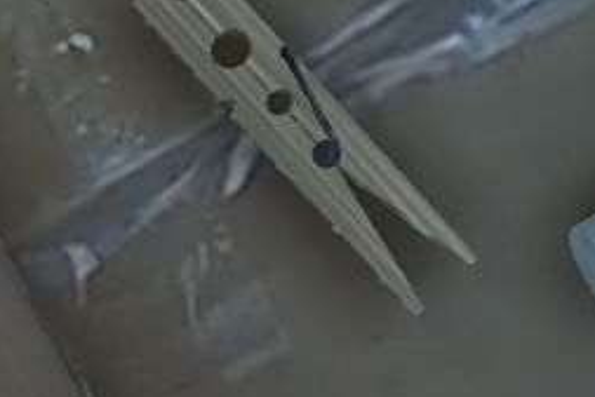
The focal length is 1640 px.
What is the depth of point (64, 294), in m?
0.245
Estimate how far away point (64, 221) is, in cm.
24.6
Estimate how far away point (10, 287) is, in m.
0.235
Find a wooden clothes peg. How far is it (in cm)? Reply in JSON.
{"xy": [316, 109], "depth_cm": 23.3}
